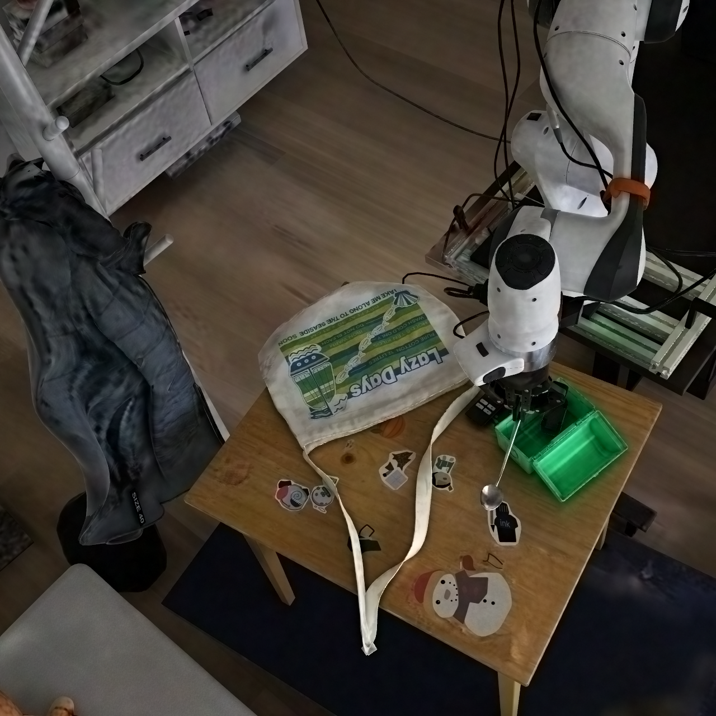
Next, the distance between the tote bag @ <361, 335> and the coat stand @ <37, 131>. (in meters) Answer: 0.63 meters
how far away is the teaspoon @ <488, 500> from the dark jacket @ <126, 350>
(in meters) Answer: 0.59 meters
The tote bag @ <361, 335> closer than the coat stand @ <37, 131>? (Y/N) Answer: N
